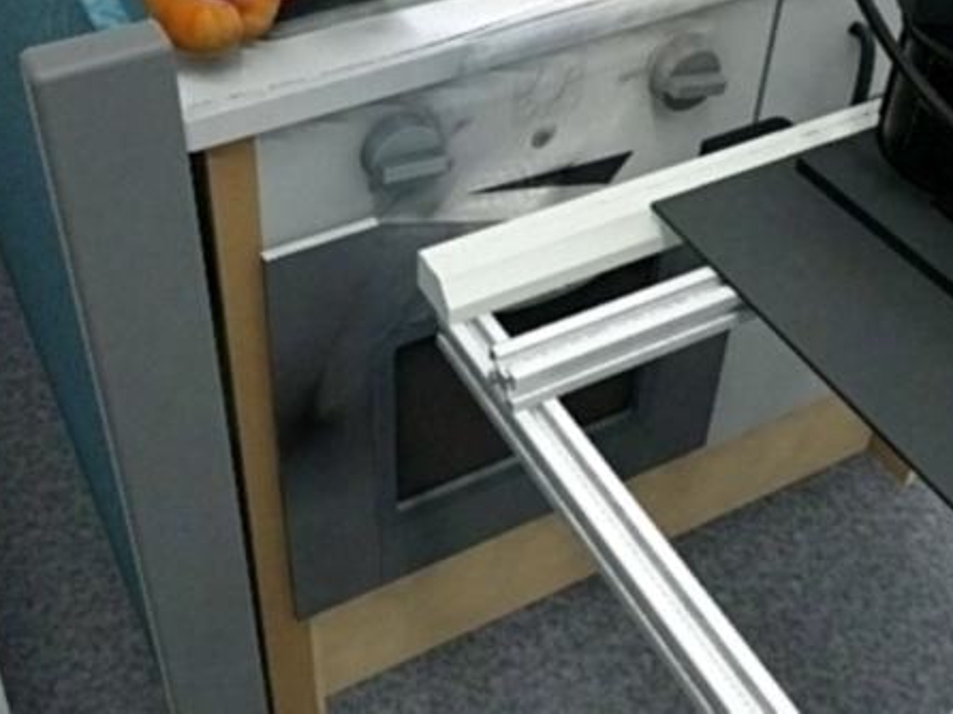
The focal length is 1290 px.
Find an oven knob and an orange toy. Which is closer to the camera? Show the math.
Oven knob: at (697, 63), depth ≈ 72.3 cm
Orange toy: at (216, 16), depth ≈ 58.6 cm
Comparison: 58.6 < 72.3
Answer: orange toy
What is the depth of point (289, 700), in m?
0.934
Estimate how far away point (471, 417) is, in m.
0.837
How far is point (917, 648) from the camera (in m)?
1.100
